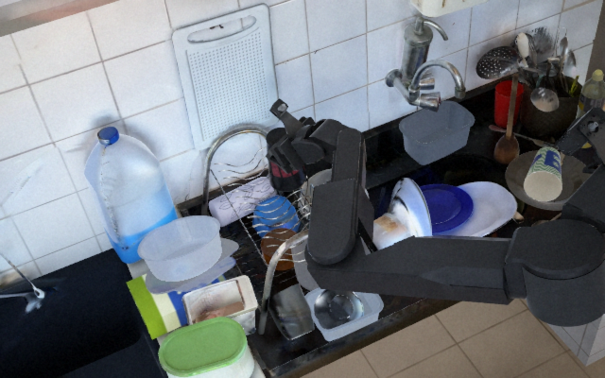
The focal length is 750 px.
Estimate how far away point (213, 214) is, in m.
1.829
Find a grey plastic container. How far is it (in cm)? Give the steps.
Position in the image: (442, 125)
Edges: (404, 147), (471, 113)
Size in the image = √((471 − 404)² + (147 − 113)²) = 75 px
Actual size ≈ 19.6 cm
Depth = focal length × actual size ÷ size in the image = 750 × 19.6 ÷ 75 = 196.0 cm
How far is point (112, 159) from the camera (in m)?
1.543
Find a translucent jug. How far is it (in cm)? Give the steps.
Position in the image: (146, 204)
Edges: (96, 209), (166, 184)
Size in the image = √((166 − 96)² + (209 − 184)²) = 74 px
Actual size ≈ 16.2 cm
Depth = focal length × actual size ÷ size in the image = 750 × 16.2 ÷ 74 = 164.2 cm
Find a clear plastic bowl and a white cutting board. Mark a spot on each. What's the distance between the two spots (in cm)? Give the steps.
Clear plastic bowl: at (194, 247), depth ≈ 171.0 cm
White cutting board: at (216, 91), depth ≈ 167.6 cm
Difference in the image plane ≈ 35.8 cm
Depth difference = 171.0 − 167.6 = 3.4 cm
Total distance = √(difference in the image plane² + depth difference²) = √(35.8² + 3.4²) = 36.0 cm
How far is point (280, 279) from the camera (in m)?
1.742
